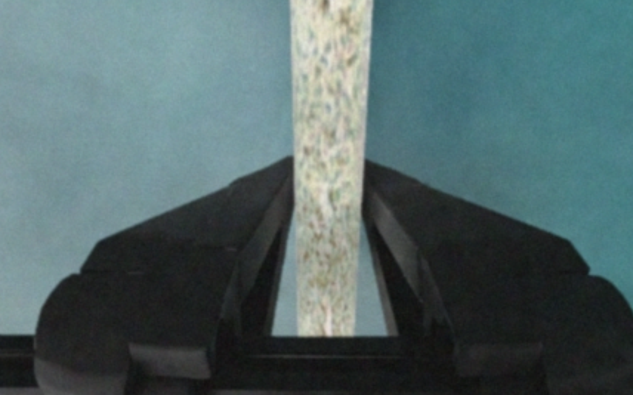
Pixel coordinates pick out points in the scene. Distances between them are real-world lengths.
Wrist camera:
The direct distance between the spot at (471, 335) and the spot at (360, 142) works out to 2.2 inches.
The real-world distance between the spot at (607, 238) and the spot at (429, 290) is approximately 6.9 inches.
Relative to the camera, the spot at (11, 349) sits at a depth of 3.6 inches.
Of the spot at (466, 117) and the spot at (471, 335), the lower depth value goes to the spot at (471, 335).
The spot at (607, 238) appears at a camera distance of 9.4 inches.
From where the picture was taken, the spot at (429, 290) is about 3.7 inches away.
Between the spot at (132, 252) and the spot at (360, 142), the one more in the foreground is the spot at (132, 252).
